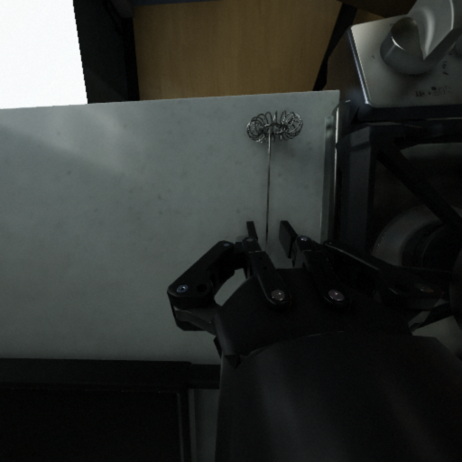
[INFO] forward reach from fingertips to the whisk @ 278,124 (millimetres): 14
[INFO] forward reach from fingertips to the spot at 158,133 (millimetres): 51
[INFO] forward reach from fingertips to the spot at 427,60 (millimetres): 31
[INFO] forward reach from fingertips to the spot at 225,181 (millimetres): 33
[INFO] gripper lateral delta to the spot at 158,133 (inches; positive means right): -4.6
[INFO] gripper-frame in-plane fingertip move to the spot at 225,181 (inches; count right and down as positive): (-1.7, -1.7)
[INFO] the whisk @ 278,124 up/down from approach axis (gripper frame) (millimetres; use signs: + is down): -95
